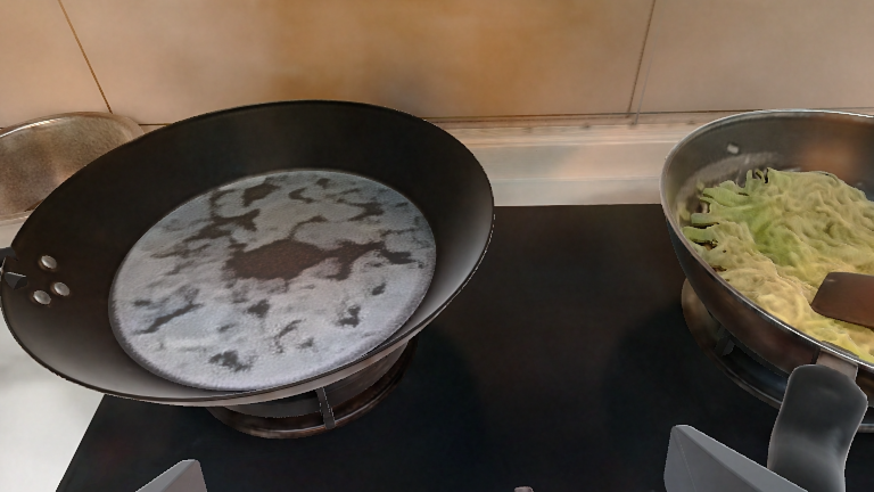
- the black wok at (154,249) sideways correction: left 223 mm
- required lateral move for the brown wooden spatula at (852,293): right
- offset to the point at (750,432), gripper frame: right 242 mm, down 213 mm, forward 247 mm
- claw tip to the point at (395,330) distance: 276 mm
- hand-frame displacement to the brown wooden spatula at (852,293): right 312 mm, down 112 mm, forward 278 mm
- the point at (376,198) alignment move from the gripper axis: left 47 mm, down 75 mm
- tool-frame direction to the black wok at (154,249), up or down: down
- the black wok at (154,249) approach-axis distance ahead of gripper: 337 mm
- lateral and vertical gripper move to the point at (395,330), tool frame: left 24 mm, down 121 mm
